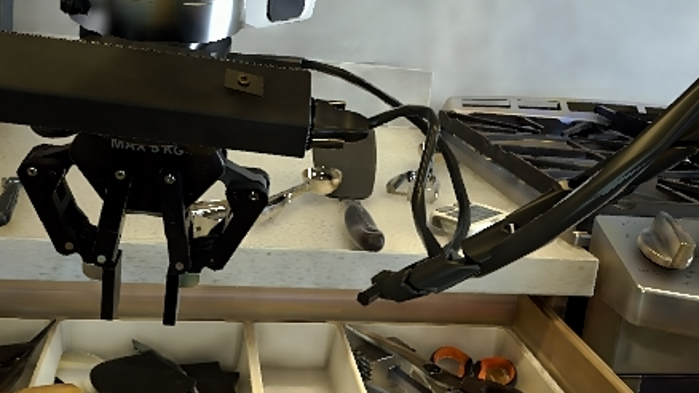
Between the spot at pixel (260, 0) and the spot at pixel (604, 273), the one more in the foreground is the spot at pixel (260, 0).
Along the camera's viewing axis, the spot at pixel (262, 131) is 338 mm out.
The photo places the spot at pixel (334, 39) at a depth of 1343 mm.
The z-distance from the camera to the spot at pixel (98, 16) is 374 mm.
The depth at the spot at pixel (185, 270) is 467 mm.
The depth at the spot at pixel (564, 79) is 1444 mm.
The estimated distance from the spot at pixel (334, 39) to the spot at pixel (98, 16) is 990 mm.
